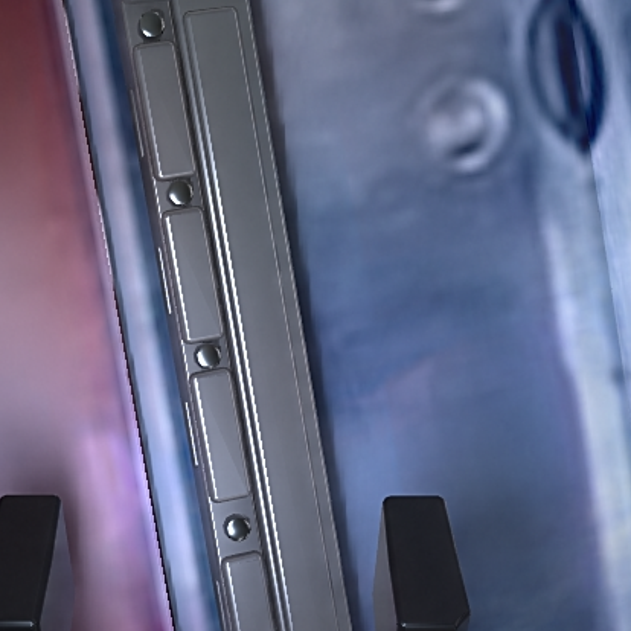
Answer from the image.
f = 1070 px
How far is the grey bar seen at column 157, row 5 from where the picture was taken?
That's 5.9 in.

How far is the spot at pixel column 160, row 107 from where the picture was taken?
That's 5.8 in.

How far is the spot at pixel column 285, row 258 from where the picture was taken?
That's 6.0 in.

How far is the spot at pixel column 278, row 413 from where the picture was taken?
That's 6.0 in.

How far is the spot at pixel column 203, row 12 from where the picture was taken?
That's 5.9 in.

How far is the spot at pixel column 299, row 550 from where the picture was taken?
That's 6.0 in.

